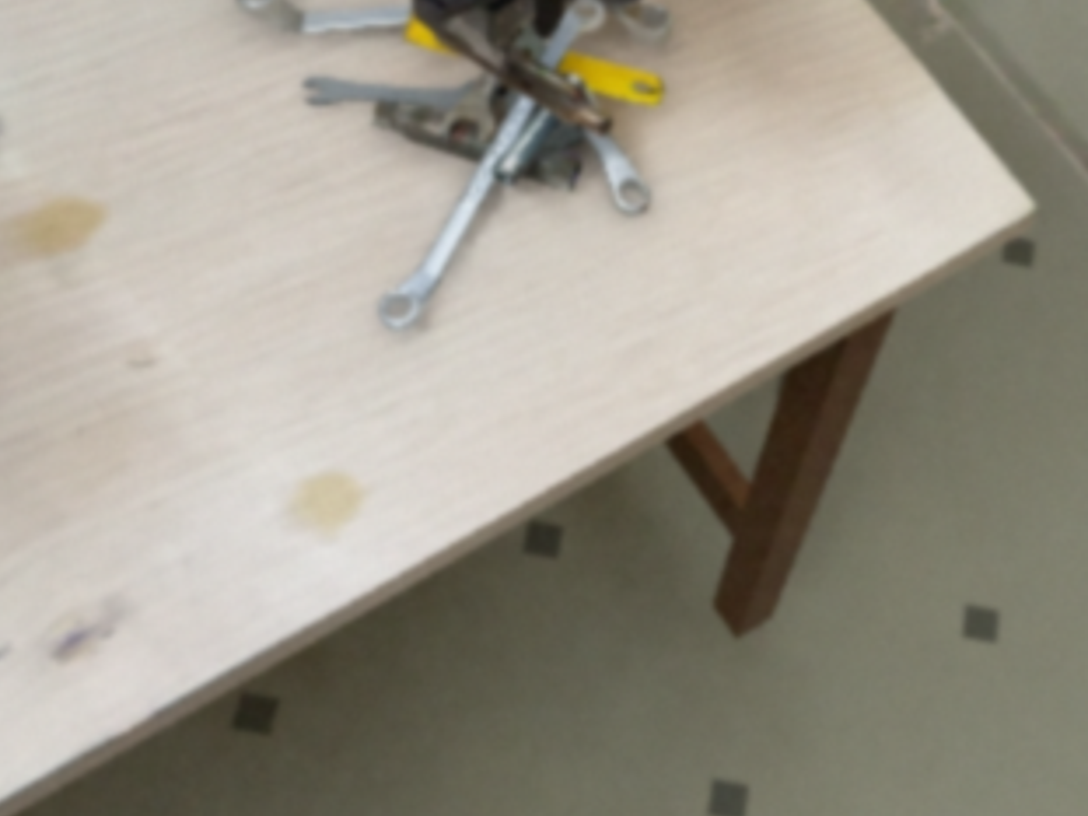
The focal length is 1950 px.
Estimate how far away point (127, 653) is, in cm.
95.8
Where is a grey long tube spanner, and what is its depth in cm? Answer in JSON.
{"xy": [414, 117], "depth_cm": 110.5}
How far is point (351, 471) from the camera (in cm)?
102.1
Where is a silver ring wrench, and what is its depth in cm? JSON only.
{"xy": [418, 295], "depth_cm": 106.4}
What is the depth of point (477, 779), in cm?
168.4
